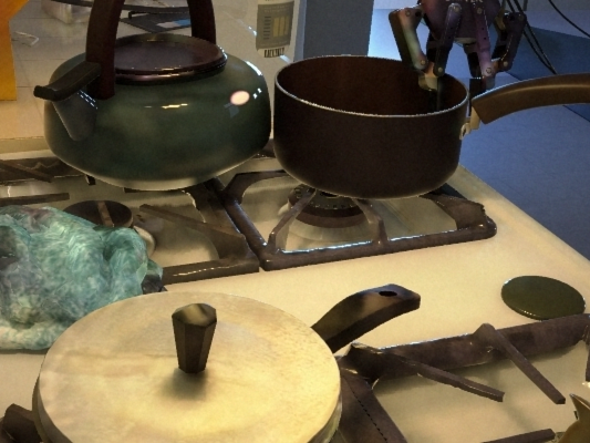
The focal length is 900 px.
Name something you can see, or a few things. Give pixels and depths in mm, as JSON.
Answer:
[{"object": "burner grate", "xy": [360, 375], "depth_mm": 604}, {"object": "dark saucepan", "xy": [343, 135], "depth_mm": 775}, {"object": "dark green kettle", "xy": [196, 136], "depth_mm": 761}, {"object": "lidded pot", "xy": [347, 328], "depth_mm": 531}]

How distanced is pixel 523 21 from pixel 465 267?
26.9 centimetres

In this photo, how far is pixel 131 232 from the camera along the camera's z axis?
2.168 ft

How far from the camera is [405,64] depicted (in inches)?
33.87

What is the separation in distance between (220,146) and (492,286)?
0.259m

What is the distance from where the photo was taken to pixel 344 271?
74.8 centimetres

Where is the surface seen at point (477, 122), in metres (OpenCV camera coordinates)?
(0.169, -0.091, 0.826)

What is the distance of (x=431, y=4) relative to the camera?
0.844 metres

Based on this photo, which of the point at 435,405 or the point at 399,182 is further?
the point at 399,182

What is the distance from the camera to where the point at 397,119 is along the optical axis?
0.765 meters

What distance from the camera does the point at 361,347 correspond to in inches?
23.68

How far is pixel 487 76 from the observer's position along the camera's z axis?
2.850 ft

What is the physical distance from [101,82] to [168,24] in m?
0.680

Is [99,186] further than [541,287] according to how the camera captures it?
Yes

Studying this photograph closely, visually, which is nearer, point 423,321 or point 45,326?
point 45,326

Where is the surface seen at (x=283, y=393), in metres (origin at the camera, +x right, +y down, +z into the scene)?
(-0.006, 0.086, 0.448)

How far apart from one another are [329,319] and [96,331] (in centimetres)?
13.9

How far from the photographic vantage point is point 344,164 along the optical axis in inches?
30.99
